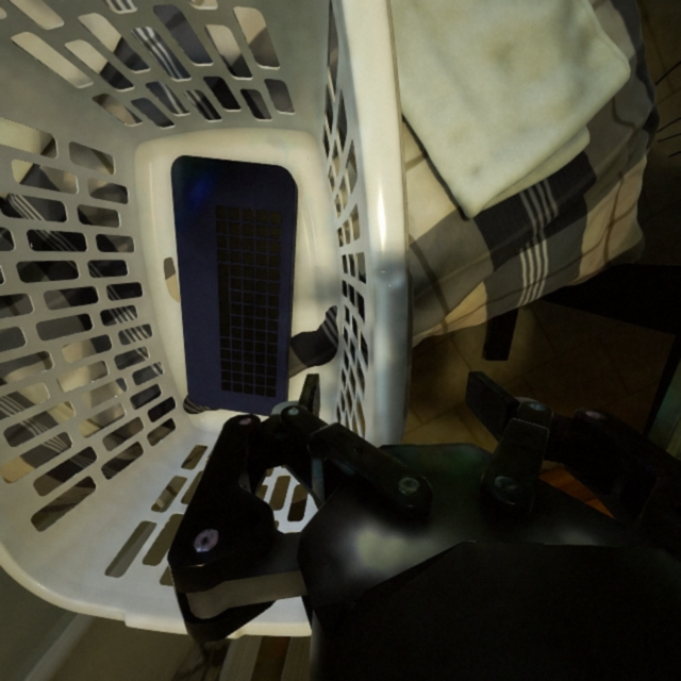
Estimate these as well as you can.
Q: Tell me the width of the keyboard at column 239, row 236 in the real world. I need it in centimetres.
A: 17 cm wide.
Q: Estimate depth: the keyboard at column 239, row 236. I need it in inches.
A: About 15 in from the camera.
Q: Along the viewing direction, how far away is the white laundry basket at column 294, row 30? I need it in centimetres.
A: About 21 cm from the camera.
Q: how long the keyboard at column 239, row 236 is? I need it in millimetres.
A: I'd say 374 mm.
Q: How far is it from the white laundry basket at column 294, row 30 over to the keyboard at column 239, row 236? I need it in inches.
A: Estimated: 9 in.
